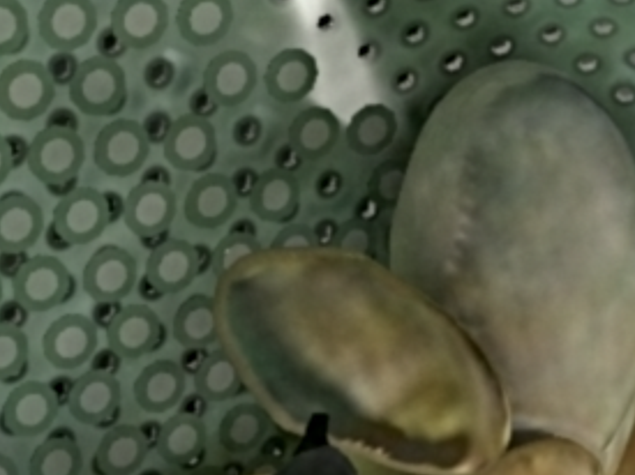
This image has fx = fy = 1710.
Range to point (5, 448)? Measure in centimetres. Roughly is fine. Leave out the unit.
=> 26
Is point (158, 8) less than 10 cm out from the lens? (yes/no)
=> No
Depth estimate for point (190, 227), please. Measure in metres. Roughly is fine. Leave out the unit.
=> 0.27
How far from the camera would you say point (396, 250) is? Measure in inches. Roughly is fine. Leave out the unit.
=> 10
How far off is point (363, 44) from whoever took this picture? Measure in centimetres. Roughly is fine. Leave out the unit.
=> 27
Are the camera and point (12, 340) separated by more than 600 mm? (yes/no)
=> No
